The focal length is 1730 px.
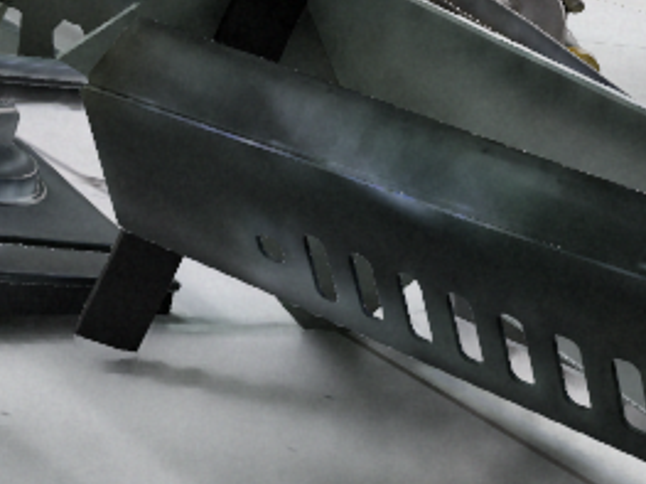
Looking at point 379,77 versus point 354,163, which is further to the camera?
point 379,77

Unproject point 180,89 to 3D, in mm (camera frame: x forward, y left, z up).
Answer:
(268, 22, 24)

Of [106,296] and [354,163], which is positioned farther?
[106,296]

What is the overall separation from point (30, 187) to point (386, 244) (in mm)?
181

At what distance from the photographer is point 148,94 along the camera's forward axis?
0.271 meters

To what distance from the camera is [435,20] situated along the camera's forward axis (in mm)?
311

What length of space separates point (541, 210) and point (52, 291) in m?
0.165

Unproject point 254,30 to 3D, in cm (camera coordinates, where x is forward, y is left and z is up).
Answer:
(34.6, 1.4, 4.2)

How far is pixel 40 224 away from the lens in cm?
39.0

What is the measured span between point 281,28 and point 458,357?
12.2 centimetres

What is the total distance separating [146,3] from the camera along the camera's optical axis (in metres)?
0.338

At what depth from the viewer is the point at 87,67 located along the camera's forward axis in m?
0.343

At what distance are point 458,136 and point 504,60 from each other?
0.210ft

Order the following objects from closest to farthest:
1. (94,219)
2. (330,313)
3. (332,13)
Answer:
(330,313)
(332,13)
(94,219)

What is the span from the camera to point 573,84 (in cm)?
28.3

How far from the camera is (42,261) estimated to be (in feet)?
1.202

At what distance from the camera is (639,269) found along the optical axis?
21.2 cm
